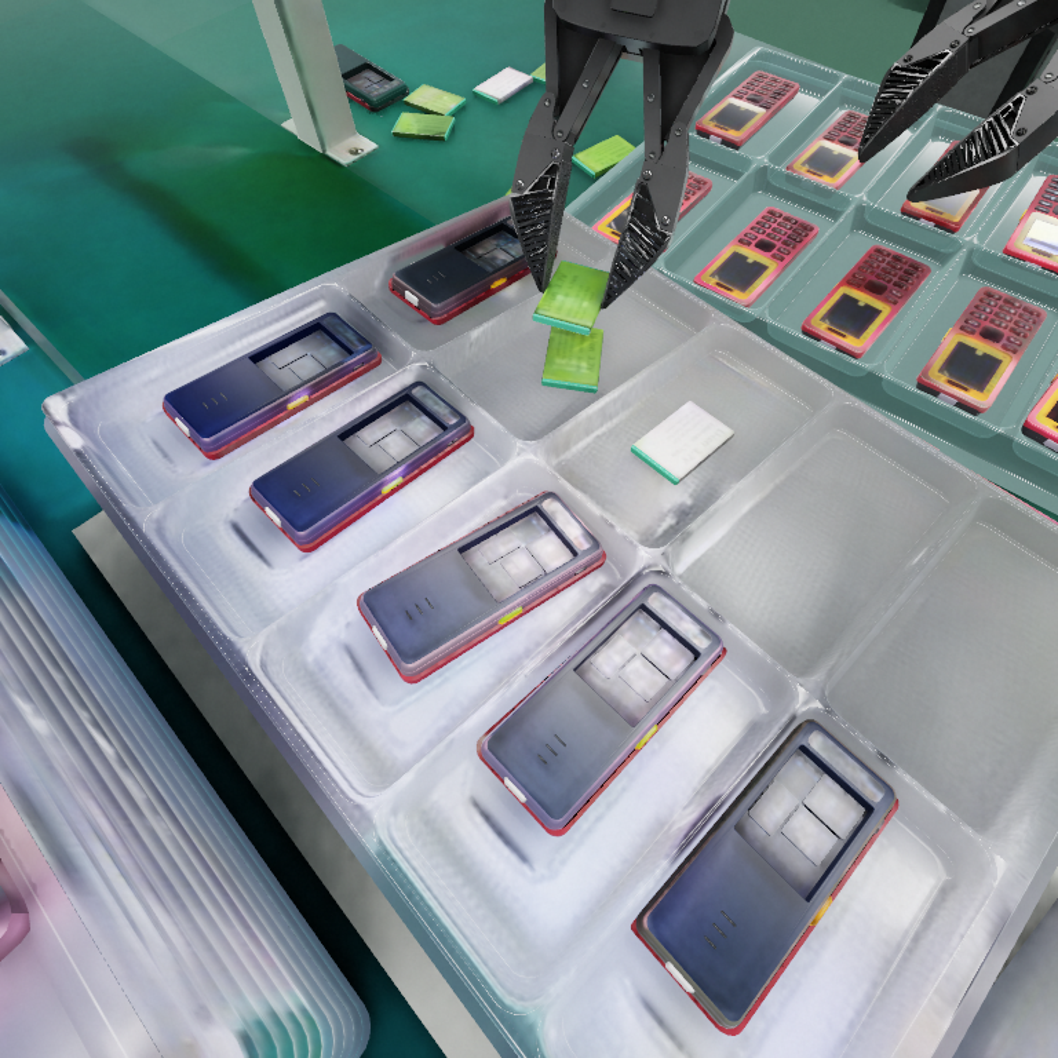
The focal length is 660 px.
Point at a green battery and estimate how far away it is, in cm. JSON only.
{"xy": [584, 287], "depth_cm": 39.6}
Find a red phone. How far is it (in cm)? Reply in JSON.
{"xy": [748, 267], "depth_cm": 51.8}
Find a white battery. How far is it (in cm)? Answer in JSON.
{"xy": [681, 440], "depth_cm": 38.5}
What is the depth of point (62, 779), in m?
0.219
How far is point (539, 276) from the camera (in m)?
0.391
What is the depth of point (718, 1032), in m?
0.239
